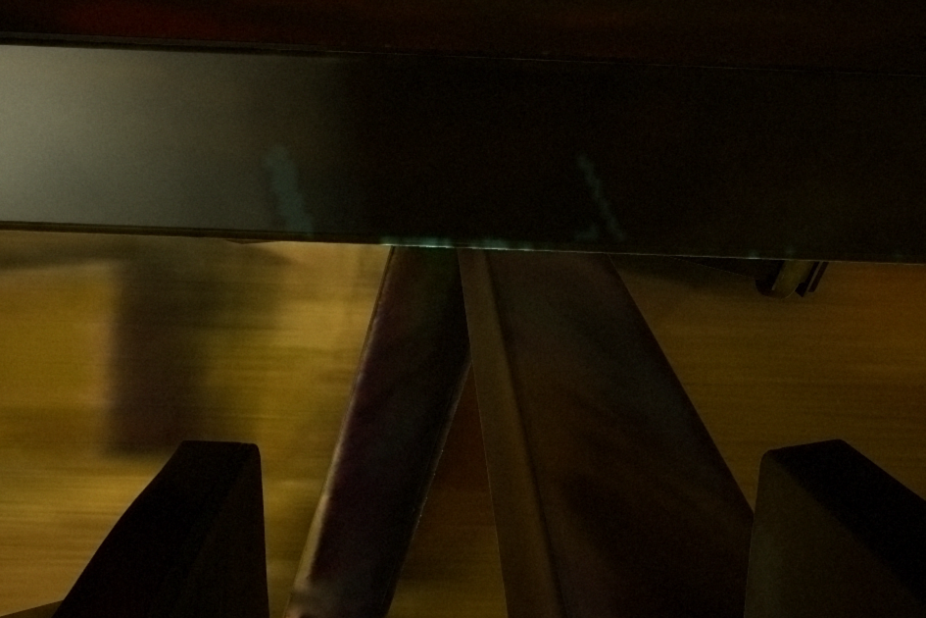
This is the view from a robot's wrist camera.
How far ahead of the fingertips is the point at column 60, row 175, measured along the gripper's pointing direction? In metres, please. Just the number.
0.025

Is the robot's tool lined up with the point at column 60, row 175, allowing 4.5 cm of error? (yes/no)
No.

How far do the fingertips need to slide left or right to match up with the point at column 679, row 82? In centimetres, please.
right: 2.0

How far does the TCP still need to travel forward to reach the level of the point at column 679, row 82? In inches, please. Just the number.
0.9

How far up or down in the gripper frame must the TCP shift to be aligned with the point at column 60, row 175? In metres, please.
up: 0.032

